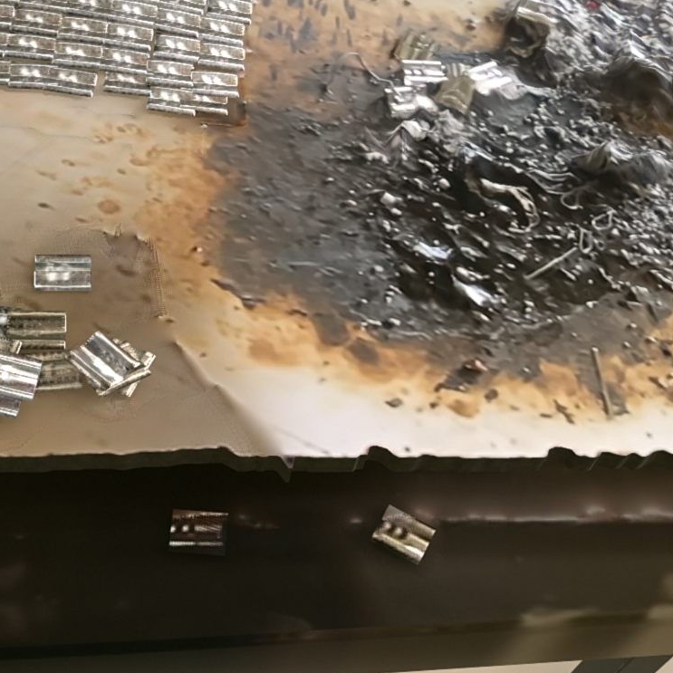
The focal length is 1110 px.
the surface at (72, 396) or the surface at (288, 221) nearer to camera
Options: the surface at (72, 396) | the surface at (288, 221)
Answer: the surface at (72, 396)
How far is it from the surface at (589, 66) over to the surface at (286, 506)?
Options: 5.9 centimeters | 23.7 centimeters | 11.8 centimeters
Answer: 23.7 centimeters
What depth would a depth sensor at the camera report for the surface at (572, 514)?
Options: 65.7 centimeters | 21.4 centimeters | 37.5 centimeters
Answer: 37.5 centimeters
